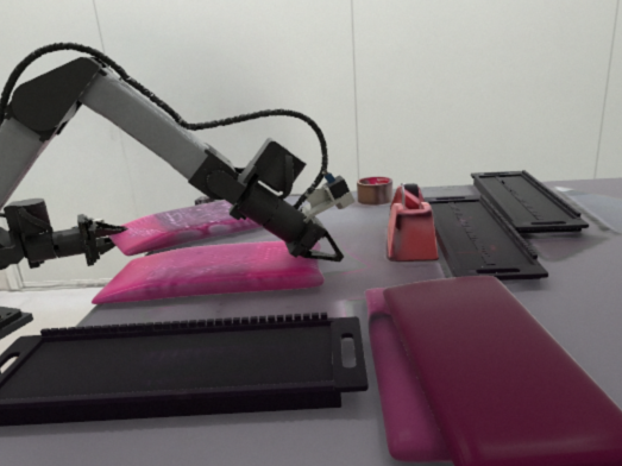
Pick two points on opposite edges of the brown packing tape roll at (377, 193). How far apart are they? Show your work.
Actual size ≈ 8.7 cm
Edges: (357, 191), (392, 191)
Size in pixels = 392 - 357 = 35 px
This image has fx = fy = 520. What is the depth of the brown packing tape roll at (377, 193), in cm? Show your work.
Depth = focal length * actual size / size in pixels = 520 * 8.7 / 35 = 129.3 cm
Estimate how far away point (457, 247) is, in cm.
93.4
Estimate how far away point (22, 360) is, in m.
0.642
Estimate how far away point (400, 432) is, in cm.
48.8
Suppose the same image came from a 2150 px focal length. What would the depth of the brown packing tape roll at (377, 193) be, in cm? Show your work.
Depth = focal length * actual size / size in pixels = 2150 * 8.7 / 35 = 534.4 cm
